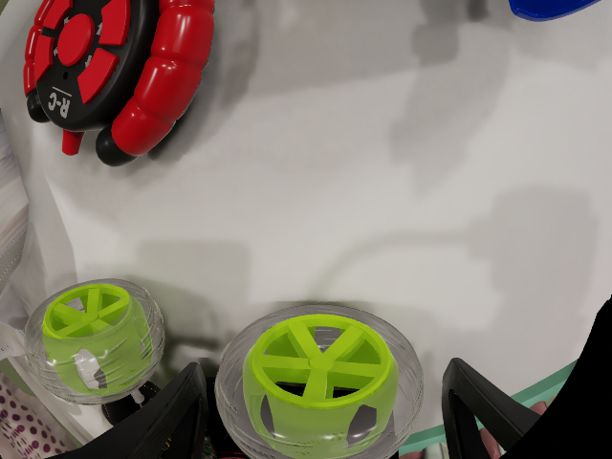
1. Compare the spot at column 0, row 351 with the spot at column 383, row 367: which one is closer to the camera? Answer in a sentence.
Of the two, the spot at column 0, row 351 and the spot at column 383, row 367, the one nearest the camera is the spot at column 383, row 367.
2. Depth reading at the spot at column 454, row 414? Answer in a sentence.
The spot at column 454, row 414 appears at a camera distance of 92 mm.
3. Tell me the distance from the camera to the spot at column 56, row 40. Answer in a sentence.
The distance between the lens and the spot at column 56, row 40 is 74 mm.
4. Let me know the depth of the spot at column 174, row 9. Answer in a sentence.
The spot at column 174, row 9 lies at roughly 70 mm from the camera.
